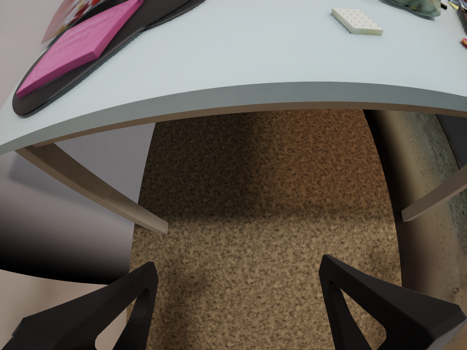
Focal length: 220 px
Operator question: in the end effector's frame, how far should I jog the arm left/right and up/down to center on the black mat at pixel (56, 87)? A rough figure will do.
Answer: left: 21 cm, up: 12 cm
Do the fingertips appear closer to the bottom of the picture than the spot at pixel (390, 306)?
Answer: no
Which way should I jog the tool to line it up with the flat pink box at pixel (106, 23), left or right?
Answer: left
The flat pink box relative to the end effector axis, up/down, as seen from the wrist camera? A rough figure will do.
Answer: up: 21 cm
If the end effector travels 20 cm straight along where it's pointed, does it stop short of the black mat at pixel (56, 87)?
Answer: no
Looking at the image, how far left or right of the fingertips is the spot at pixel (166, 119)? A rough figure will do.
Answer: left: 9 cm
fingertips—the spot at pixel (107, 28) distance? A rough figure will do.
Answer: 31 cm
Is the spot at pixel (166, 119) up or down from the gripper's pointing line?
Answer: up
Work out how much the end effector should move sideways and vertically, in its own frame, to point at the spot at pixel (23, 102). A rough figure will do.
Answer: left: 31 cm, up: 11 cm
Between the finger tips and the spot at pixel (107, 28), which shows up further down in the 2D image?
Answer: the finger tips
